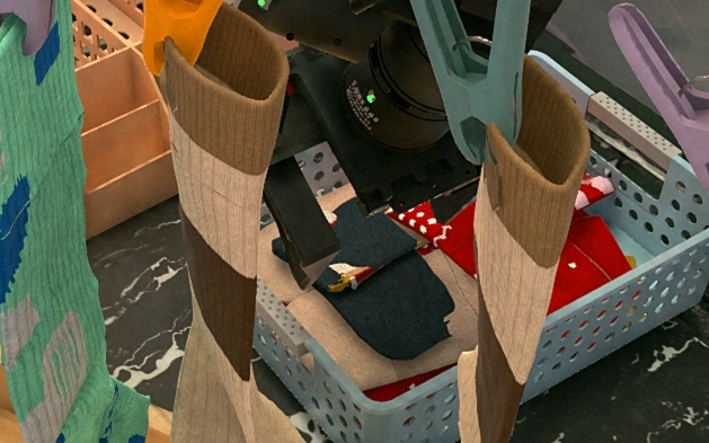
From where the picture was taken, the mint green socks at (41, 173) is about 44.6 cm away.
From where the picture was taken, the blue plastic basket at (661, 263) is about 79.0 cm away.
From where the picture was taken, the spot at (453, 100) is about 35.2 cm away.
